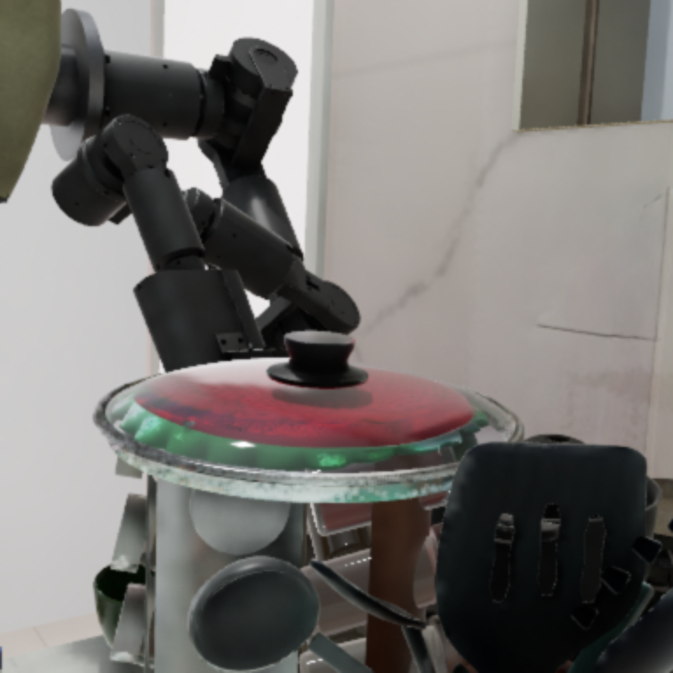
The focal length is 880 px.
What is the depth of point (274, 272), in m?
0.892
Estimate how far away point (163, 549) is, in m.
0.472
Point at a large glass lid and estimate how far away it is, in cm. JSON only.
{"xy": [332, 453], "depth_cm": 40.9}
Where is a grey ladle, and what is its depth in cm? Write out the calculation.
Location: (262, 635)
Endpoints: (206, 662), (298, 569)
Apparent size = sqrt((298 - 206)^2 + (662 - 569)^2) = 131 px
Real size ≈ 6.0 cm
Depth = focal length * real size / apparent size = 880 * 6.0 / 131 = 40.3 cm
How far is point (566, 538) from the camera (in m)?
0.336
